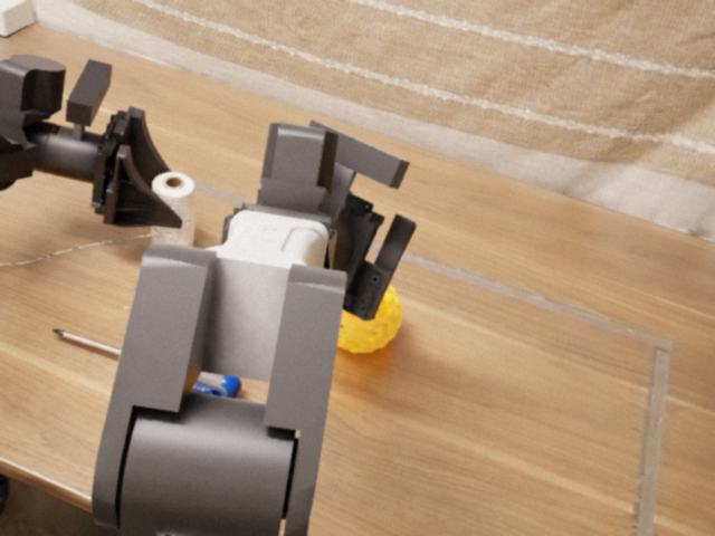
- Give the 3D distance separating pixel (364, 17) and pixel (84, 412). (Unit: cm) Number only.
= 68.0
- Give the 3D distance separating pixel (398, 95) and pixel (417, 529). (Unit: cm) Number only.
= 68.5
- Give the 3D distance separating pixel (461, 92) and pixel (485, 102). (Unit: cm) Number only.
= 3.7
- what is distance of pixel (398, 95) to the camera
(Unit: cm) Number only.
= 123.3
